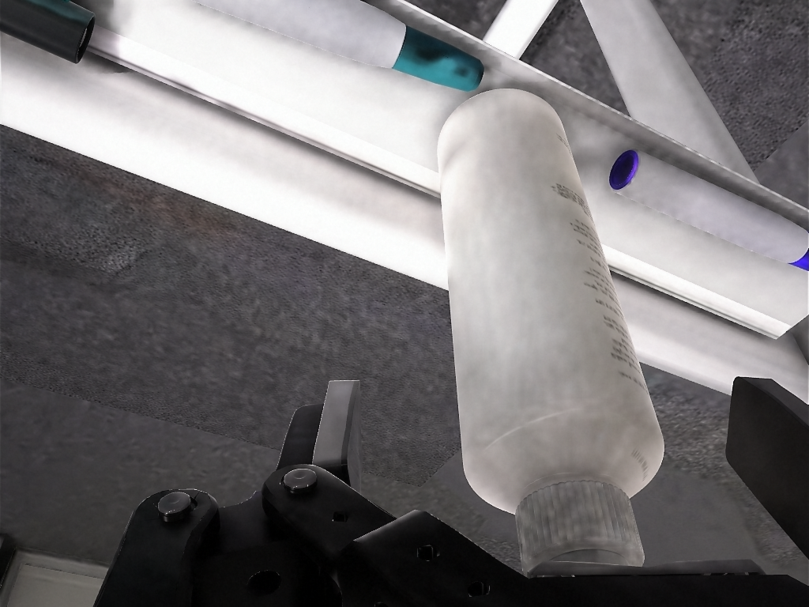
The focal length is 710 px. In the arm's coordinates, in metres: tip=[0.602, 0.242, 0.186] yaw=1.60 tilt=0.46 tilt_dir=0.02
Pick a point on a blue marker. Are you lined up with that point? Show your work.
Blue marker: pixel (713, 218)
Spot straight below the gripper: (488, 107)
Error right in the picture ≈ 0.089 m
Error up in the picture ≈ -0.040 m
Picture right, in the arm's axes = (cos(yaw), sin(yaw)) = (cos(1.60), sin(1.60)) = (-0.029, 1.000)
Picture up, in the arm's axes = (-sin(yaw), cos(yaw)) = (-1.000, -0.029)
Move = error right × picture right + error up × picture up = 0.089 × (-0.029, 1.000) + (-0.040) × (-1.000, -0.029) = (0.037, 0.090) m
Goal = tip + move = (0.602, 0.242) + (0.037, 0.090) = (0.639, 0.332) m
Length of the move = √(0.037² + 0.090²) = 0.097 m
Lined up (within 0.02 m)? 0.097 ≥ 0.02, so no
